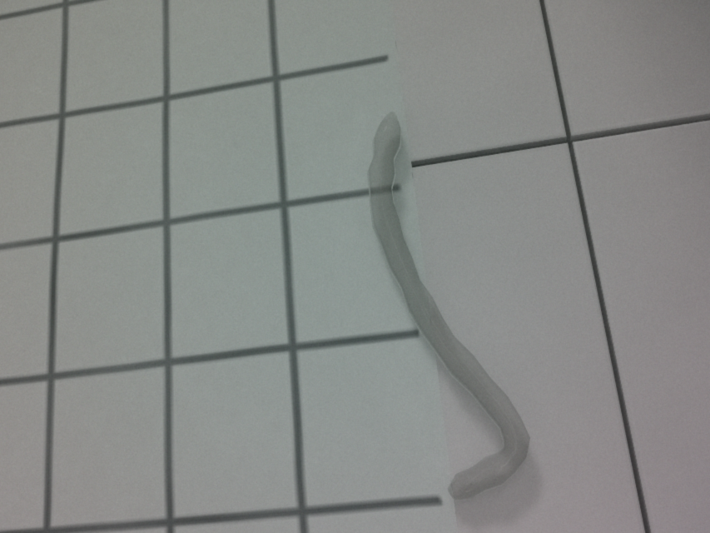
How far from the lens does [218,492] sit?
222 mm

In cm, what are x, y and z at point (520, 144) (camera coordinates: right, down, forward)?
(5.1, -3.8, 24.0)

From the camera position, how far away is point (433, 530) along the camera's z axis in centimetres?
21.0

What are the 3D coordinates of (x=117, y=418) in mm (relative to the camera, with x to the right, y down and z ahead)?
(-73, 47, 234)

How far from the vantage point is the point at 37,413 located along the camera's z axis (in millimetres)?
239

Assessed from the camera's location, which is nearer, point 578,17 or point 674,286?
point 674,286

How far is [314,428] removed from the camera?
0.223 m

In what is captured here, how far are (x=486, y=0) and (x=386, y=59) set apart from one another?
1.51 inches

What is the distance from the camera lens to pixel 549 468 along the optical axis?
21.0 cm

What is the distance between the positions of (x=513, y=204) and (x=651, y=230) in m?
0.039

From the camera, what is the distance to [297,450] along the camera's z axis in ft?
0.729

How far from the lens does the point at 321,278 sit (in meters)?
0.236

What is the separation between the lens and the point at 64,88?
0.274 m

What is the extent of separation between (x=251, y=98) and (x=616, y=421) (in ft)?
0.501

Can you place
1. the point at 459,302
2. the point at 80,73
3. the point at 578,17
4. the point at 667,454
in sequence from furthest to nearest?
the point at 80,73, the point at 578,17, the point at 459,302, the point at 667,454

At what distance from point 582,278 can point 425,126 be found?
68 millimetres

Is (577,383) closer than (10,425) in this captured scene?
Yes
